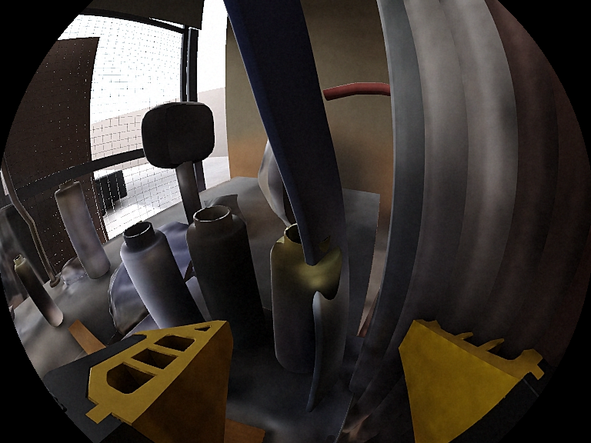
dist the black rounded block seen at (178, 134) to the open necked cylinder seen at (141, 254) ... 19.7 cm
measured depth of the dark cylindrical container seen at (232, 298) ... 12.1 cm
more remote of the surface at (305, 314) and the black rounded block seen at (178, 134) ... the black rounded block seen at (178, 134)
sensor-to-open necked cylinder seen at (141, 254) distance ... 9.2 cm
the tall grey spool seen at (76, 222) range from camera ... 19.2 cm
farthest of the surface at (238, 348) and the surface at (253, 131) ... the surface at (253, 131)
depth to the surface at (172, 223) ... 33.2 cm
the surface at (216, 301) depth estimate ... 12.0 cm
